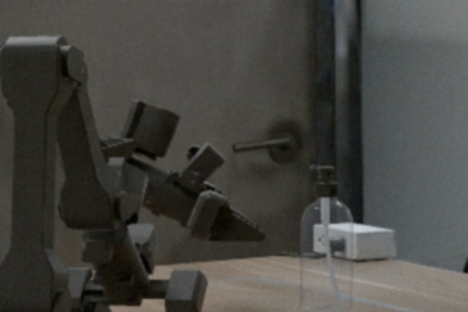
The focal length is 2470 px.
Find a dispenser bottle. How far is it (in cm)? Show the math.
Location: (328, 212)
Opposite edges: (300, 256), (352, 256)
Apparent span = 352 - 300 = 52 px
Actual span ≈ 6.9 cm
Distance = focal length * actual span / apparent span = 2470 * 6.9 / 52 = 327.8 cm
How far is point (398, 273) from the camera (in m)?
3.66
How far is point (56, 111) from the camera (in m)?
2.71
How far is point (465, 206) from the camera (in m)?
4.93
